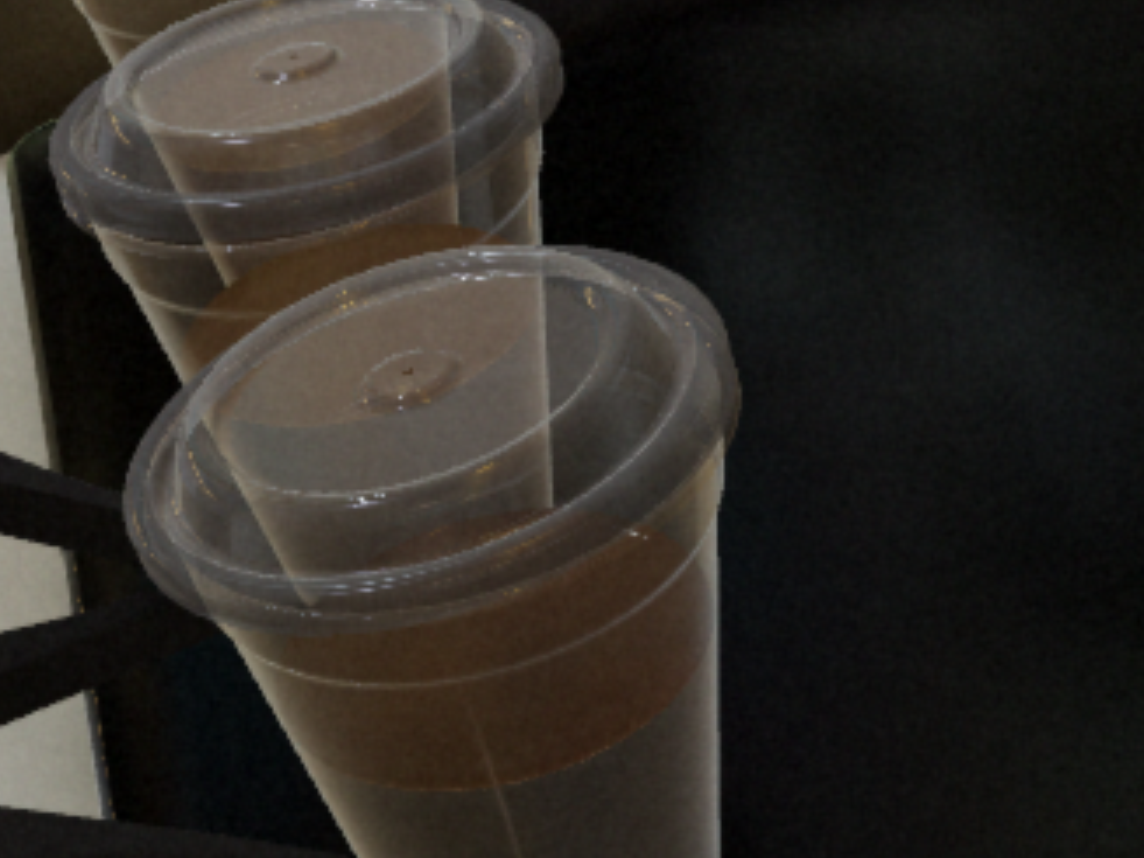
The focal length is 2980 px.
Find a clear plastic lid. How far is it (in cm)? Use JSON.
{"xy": [232, 124], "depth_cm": 51.6}
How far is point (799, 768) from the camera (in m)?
0.52
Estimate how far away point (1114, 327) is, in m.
0.61
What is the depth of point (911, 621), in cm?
54.6
